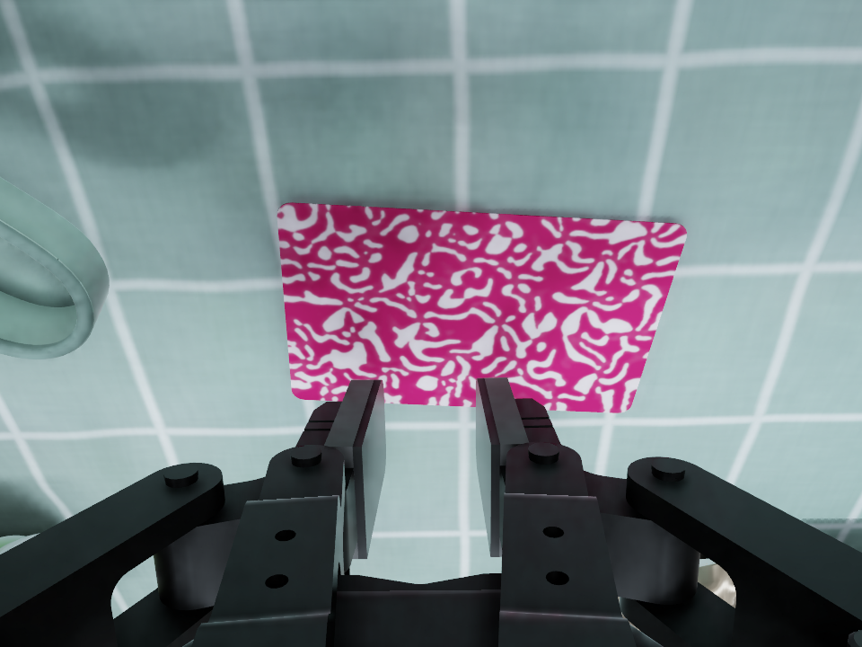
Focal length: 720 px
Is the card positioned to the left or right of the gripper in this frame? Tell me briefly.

It's right for the card.

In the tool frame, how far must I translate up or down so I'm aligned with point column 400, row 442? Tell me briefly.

Go 19 mm down.

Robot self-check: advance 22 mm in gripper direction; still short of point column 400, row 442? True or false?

true

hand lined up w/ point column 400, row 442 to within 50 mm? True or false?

true

